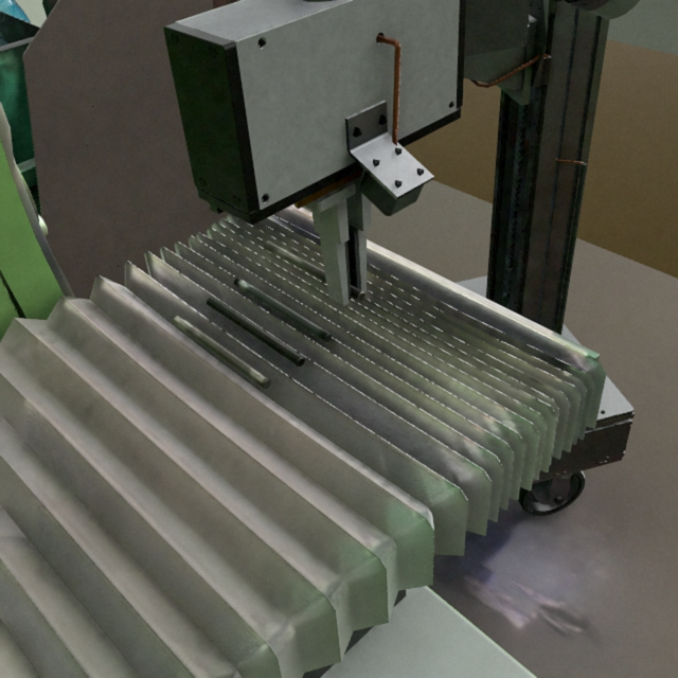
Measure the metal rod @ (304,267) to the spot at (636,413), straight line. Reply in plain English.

The 3D distance between the metal rod @ (304,267) and the spot at (636,413) comes to 66.5 inches.

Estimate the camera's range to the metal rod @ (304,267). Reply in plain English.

In camera coordinates, the metal rod @ (304,267) has a depth of 19.2 inches.

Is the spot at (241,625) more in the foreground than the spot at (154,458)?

Yes.

